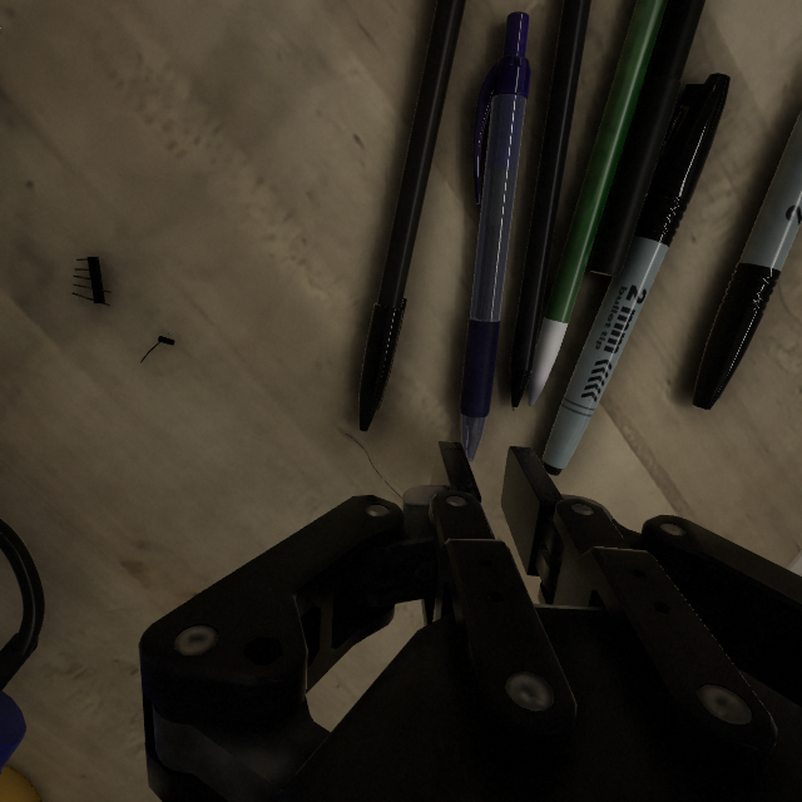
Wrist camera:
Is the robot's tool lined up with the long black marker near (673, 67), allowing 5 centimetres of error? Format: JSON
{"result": false}
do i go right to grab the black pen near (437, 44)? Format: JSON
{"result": false}
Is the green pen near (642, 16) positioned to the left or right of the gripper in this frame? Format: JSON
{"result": "right"}
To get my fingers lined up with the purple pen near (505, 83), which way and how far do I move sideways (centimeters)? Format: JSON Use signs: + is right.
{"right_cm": 0.6}
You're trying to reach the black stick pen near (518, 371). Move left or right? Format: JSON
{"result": "right"}
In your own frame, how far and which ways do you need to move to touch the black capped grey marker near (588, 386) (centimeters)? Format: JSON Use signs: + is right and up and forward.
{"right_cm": 3.9, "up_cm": 2.2, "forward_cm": 2.2}
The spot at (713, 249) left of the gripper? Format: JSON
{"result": false}
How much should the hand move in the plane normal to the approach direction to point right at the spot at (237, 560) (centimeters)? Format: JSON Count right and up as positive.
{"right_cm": -8.9, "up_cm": -5.1}
